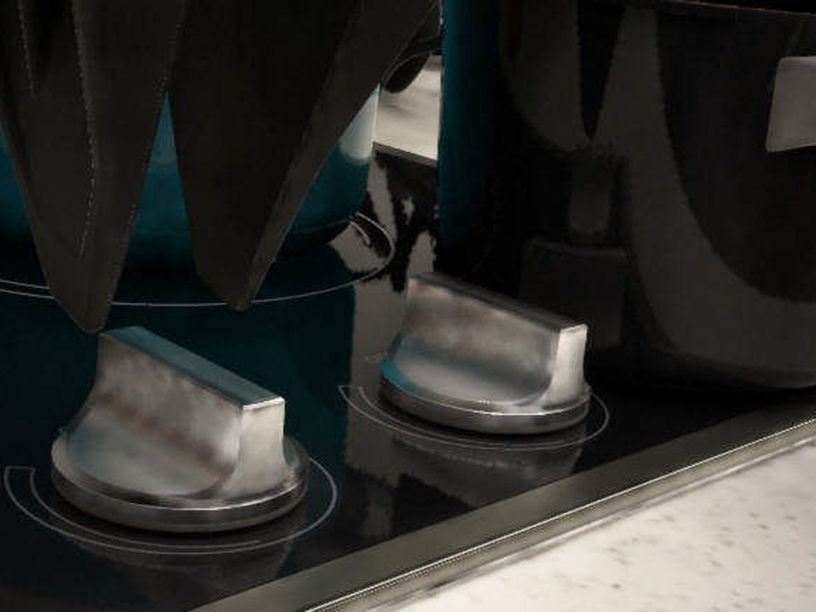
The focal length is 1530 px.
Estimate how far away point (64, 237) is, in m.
0.230
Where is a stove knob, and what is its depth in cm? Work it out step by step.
Pixel: (142, 408)
Edges: (153, 529), (222, 366)
Size in pixels = sqrt((222 - 153)^2 + (529 - 366)^2) = 177 px
True size: about 2.8 cm
Distance = focal length * true size / size in pixels = 1530 * 2.8 / 177 = 24.2 cm
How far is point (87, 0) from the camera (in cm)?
19.5
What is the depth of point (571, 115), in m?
0.300
